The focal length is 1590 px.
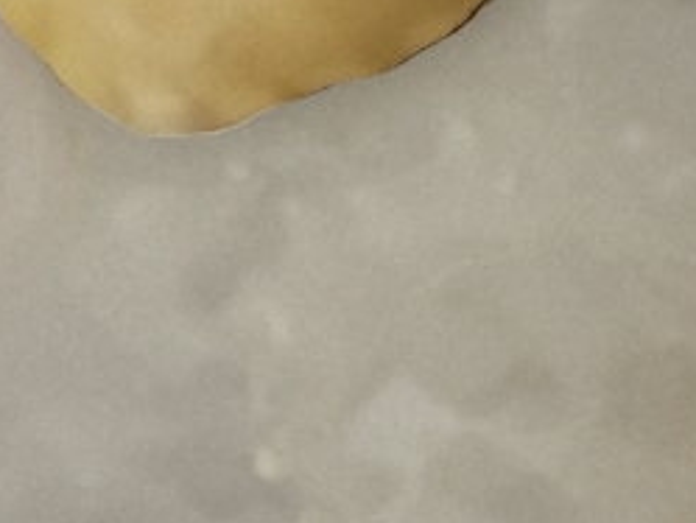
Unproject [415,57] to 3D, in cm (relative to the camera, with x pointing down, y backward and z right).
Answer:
(-2.0, -15.8, 0.7)

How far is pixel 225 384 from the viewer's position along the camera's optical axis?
179 millimetres

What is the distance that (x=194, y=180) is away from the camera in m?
0.17

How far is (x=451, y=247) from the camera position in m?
0.17

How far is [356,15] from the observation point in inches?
5.92

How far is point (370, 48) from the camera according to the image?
15.3 cm

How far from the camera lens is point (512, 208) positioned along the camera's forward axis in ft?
0.55

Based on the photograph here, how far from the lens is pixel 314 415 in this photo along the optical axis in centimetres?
18.0

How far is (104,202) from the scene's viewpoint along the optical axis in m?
0.17

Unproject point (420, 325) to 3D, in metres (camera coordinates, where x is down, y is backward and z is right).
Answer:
(0.007, -0.174, 0.008)

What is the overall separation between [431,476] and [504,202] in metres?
0.04

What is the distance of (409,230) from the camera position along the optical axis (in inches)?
6.61

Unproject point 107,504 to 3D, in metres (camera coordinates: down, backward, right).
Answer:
(0.028, -0.188, -0.028)
